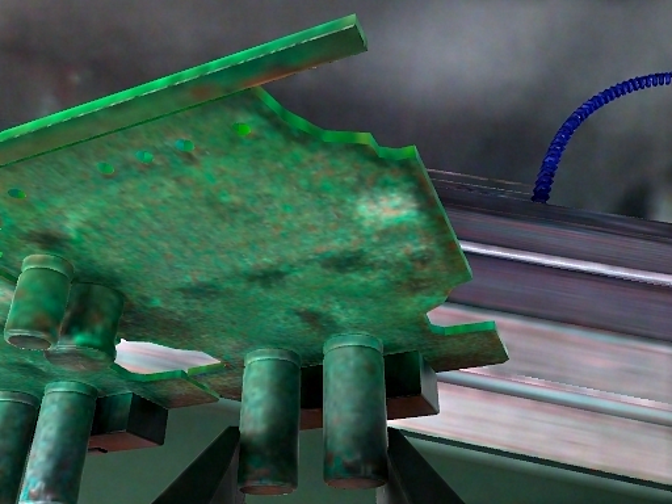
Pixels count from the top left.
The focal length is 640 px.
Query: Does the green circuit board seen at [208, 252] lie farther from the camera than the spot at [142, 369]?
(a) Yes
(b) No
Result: (b)
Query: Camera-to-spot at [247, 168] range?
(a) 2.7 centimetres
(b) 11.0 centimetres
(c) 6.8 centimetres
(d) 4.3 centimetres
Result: (c)
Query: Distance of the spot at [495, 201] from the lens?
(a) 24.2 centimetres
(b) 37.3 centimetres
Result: (a)
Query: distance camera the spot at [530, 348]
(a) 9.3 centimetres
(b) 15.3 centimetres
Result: (b)
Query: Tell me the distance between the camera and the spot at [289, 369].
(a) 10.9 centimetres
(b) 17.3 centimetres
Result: (a)
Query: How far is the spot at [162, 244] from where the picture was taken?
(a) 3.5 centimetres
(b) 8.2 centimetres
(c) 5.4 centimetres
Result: (b)
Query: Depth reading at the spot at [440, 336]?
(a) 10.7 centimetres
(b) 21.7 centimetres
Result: (a)
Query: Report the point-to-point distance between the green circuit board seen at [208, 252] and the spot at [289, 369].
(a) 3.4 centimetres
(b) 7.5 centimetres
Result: (a)
